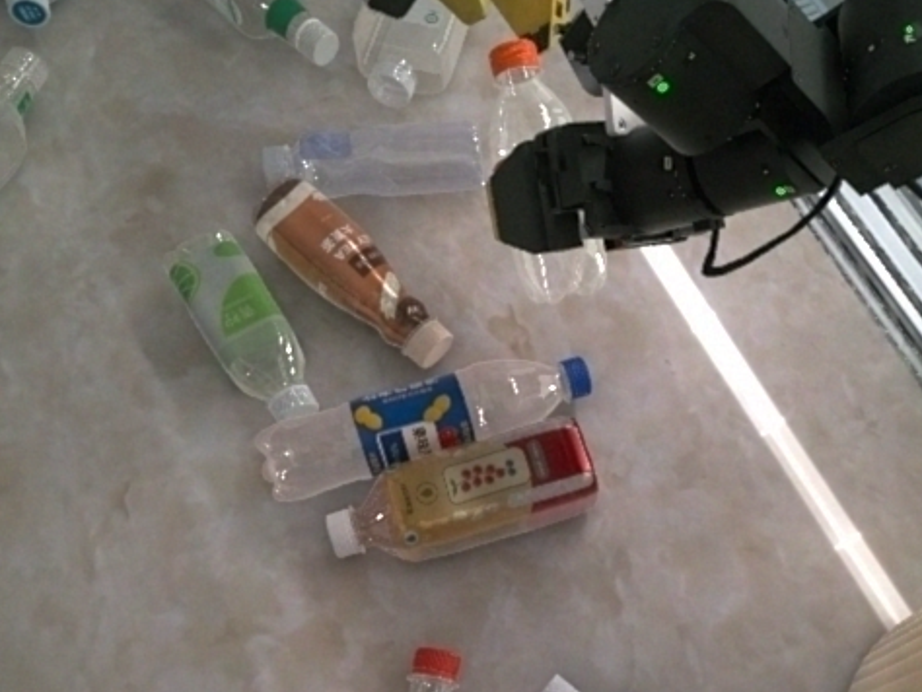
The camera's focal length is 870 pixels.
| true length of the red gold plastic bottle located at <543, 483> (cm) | 16.9 |
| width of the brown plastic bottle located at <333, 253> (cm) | 5.7 |
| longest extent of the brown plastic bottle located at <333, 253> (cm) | 15.8 |
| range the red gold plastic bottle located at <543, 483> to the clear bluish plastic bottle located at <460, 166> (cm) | 28.4 |
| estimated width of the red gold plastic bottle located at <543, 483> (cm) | 7.1 |
